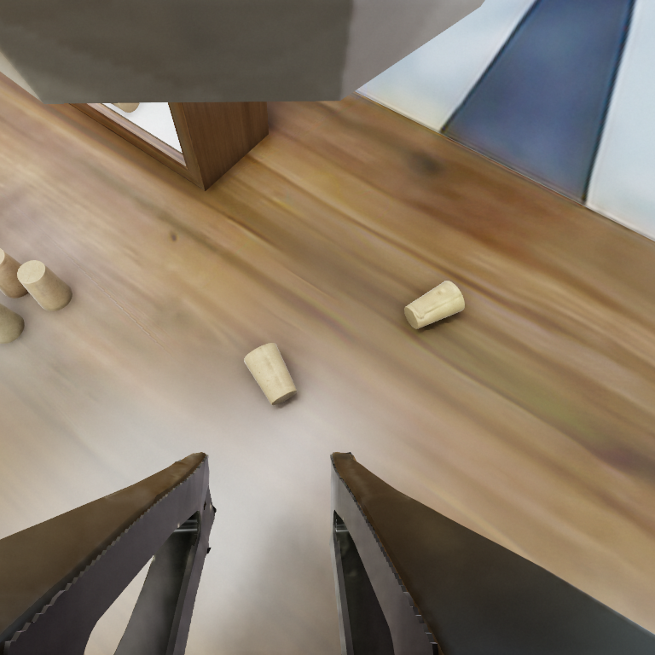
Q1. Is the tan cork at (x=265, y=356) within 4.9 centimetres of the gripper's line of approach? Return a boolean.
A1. True

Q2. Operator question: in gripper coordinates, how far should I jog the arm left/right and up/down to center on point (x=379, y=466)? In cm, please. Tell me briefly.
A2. The gripper should go 5.2 centimetres right and 7.7 centimetres down.

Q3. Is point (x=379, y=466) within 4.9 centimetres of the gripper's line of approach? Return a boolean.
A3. False

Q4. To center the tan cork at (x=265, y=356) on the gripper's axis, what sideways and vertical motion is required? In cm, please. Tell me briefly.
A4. You'd move 1.0 centimetres left and 2.2 centimetres down.

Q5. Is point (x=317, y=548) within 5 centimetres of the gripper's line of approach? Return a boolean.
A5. False

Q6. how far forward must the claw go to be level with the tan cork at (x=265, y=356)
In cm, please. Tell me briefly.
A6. 14.4 centimetres from the fingertips.

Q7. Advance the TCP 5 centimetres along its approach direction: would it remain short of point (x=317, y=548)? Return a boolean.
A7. True

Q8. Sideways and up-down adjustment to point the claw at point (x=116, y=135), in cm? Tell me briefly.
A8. Slide 13.3 centimetres left and 10.9 centimetres up.

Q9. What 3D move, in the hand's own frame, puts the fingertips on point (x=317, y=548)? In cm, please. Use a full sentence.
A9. The gripper should go 1.8 centimetres right, 10.7 centimetres down and 9.5 centimetres forward.

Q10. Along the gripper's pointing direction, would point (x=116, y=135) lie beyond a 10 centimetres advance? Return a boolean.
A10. True

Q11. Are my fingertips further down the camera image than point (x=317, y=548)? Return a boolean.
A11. False.

